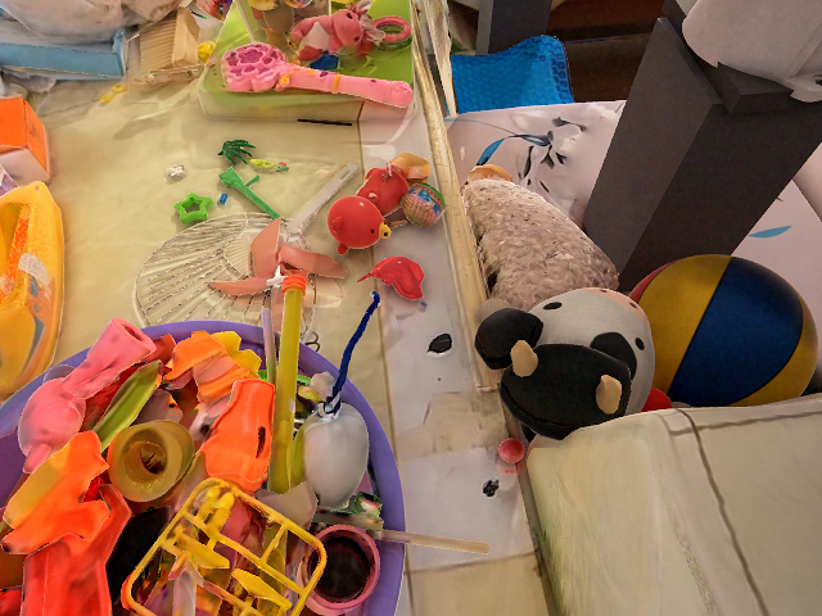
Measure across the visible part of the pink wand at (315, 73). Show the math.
Physical size ~ 26.0 cm
Opposite edges: (221, 64), (406, 82)
Size in pixels = sqrt((406 - 221)**2 + (82 - 64)**2) = 186 px
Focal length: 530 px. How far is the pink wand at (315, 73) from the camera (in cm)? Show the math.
Depth = focal length * physical size / size in pixels = 530 * 26.0 / 186 = 74.1 cm
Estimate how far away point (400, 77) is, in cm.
75.0
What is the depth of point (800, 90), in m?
0.44
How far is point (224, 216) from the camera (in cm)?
66.8
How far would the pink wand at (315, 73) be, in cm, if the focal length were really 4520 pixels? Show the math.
Depth = focal length * physical size / size in pixels = 4520 * 26.0 / 186 = 631.8 cm
